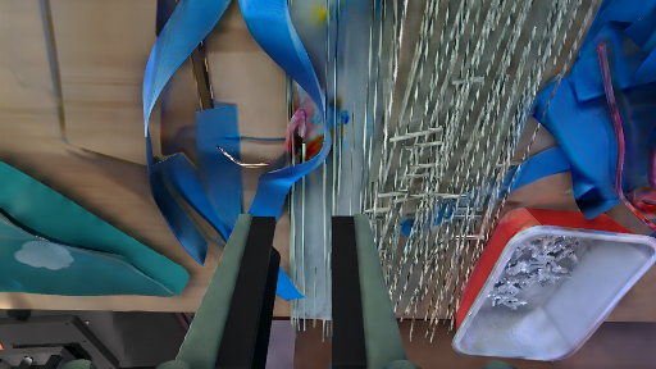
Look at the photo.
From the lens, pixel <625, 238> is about 25.3 cm away.
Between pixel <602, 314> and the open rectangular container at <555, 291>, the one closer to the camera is pixel <602, 314>.
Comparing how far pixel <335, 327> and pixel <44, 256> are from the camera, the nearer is pixel <335, 327>.
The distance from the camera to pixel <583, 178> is 25.3 cm.
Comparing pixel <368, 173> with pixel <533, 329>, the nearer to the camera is pixel <368, 173>.
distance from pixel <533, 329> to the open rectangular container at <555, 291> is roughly 4.8 cm
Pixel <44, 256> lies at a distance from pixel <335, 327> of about 37.6 cm.
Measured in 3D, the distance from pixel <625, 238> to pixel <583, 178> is 5.3 cm.
